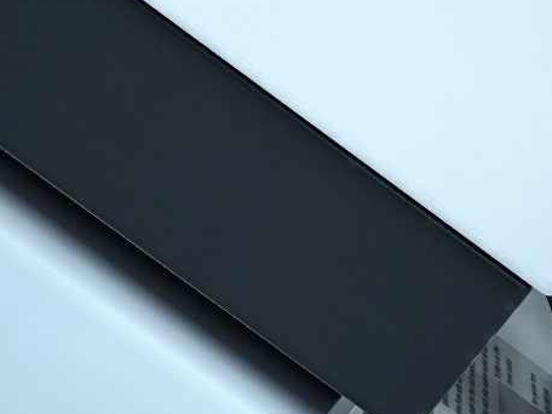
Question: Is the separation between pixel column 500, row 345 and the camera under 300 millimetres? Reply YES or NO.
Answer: NO.

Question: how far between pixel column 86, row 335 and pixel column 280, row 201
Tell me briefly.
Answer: Roughly 41 millimetres.

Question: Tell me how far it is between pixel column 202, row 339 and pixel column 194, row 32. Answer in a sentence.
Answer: I get 52 millimetres.

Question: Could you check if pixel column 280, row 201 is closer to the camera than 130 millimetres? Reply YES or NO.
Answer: NO.

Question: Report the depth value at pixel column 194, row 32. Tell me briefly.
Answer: Close to 284 millimetres.

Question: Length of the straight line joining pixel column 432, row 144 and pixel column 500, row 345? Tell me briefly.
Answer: 290 millimetres or so.

